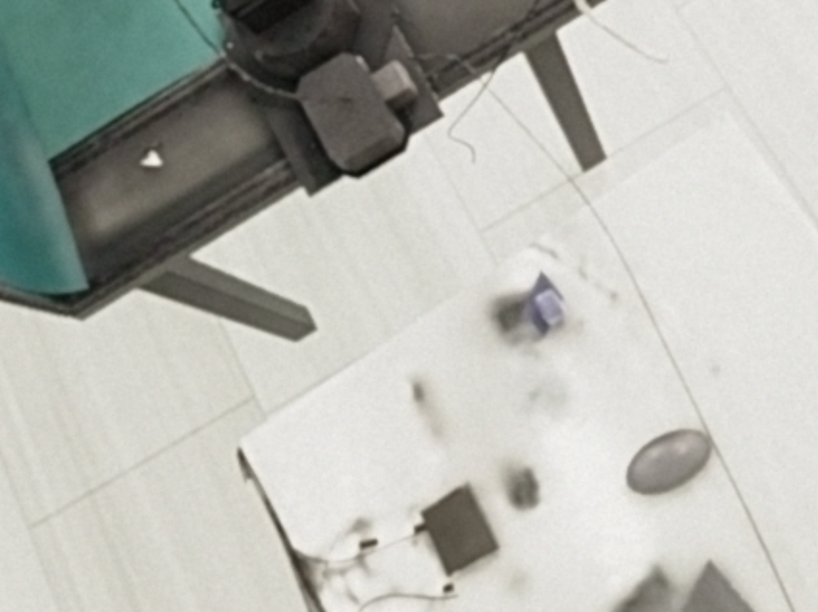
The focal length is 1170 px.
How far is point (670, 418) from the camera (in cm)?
125.1
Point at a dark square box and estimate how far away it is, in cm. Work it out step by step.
Position in the image: (447, 526)
Edges: (442, 496), (475, 561)
Apparent span = √((475 − 442)² + (561 − 496)²) = 73 px
Real span ≈ 7.7 cm
Distance from the camera = focal length × real span / apparent span = 1170 × 7.7 / 73 = 123.4 cm
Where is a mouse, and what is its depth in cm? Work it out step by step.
Position in the image: (693, 453)
Edges: (636, 494), (700, 430)
Apparent span = √((700 − 636)² + (494 − 430)²) = 91 px
Real span ≈ 9.5 cm
Distance from the camera = focal length × real span / apparent span = 1170 × 9.5 / 91 = 122.1 cm
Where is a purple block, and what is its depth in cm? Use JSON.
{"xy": [536, 310], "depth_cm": 130.6}
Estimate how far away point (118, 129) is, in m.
1.438
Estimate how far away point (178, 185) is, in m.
1.413
